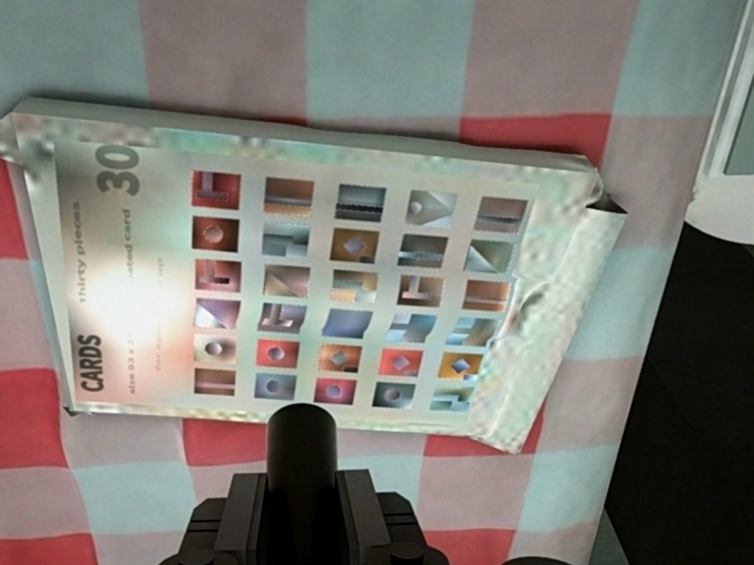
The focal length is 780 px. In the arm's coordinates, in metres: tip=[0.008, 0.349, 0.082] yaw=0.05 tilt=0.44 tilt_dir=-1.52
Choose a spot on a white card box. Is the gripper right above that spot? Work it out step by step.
White card box: at (334, 238)
Spot straight below the gripper: (296, 295)
Offset right in the picture ≈ 0.011 m
Offset up in the picture ≈ 0.017 m
Picture right, in the arm's axes = (cos(yaw), sin(yaw)) = (cos(0.05), sin(0.05)) = (0.999, 0.050)
Picture up, in the arm's axes = (-sin(yaw), cos(yaw)) = (-0.050, 0.999)
Move = offset right × picture right + offset up × picture up = 0.011 × (0.999, 0.050) + 0.017 × (-0.050, 0.999) = (0.010, 0.018) m
Target = tip + move = (0.008, 0.349) + (0.010, 0.018) = (0.018, 0.367) m
Length of the move = √(0.010² + 0.018²) = 0.021 m
Lined up (within 0.02 m)? 0.021 ≥ 0.02, so no
